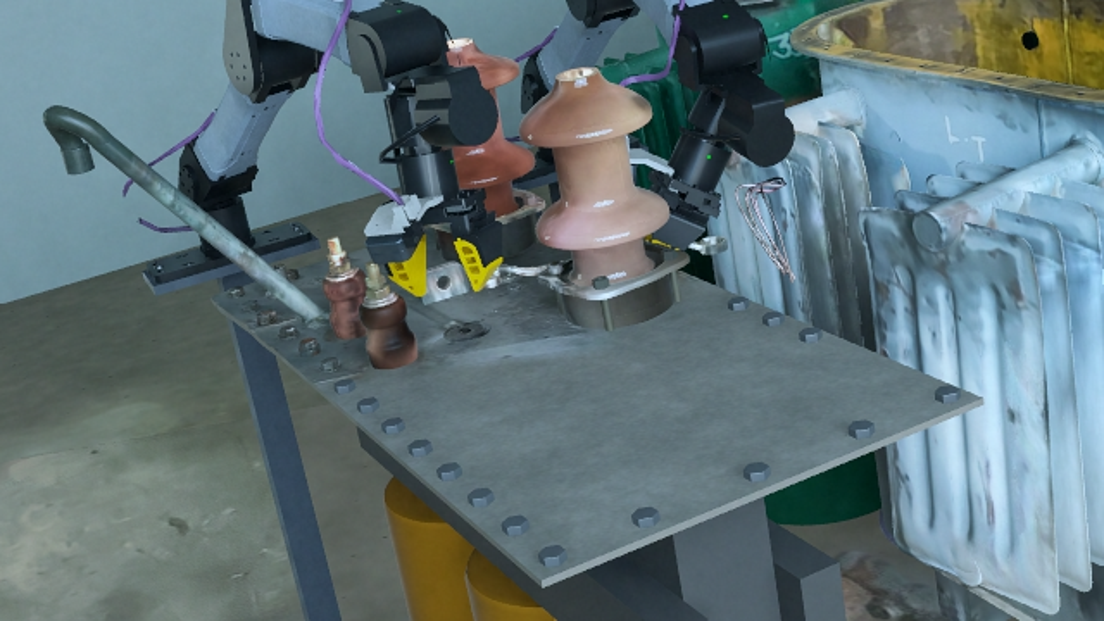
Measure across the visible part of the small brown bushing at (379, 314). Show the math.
Real size ≈ 4.5 cm
Edge pixels: (360, 319), (406, 309)
Size in pixels = √((406 - 360)² + (319 - 309)²) = 47 px
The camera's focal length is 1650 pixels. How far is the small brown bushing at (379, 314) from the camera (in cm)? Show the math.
Distance = focal length × real size / size in pixels = 1650 × 4.5 / 47 = 158.0 cm
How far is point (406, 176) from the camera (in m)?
1.59
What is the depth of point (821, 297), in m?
2.18
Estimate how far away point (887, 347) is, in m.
1.88
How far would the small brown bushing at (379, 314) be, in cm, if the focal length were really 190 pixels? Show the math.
Distance = focal length × real size / size in pixels = 190 × 4.5 / 47 = 18.2 cm
